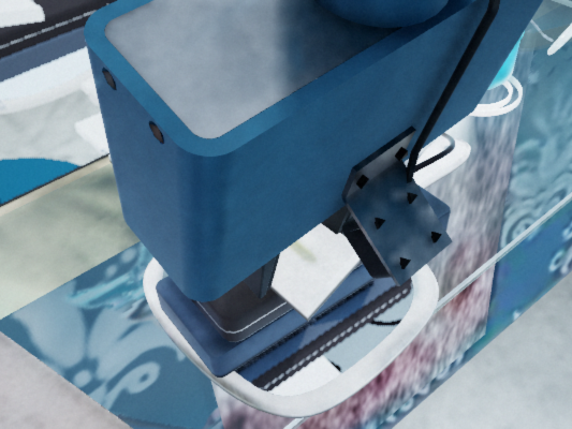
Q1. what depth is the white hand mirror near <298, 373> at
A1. 31.9 cm.

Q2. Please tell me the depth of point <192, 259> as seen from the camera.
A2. 16.7 cm.

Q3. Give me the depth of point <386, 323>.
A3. 33.9 cm.

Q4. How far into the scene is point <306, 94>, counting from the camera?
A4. 13.3 cm.

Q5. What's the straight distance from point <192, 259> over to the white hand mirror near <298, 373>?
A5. 17.0 cm.

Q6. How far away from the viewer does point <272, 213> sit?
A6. 16.9 cm.

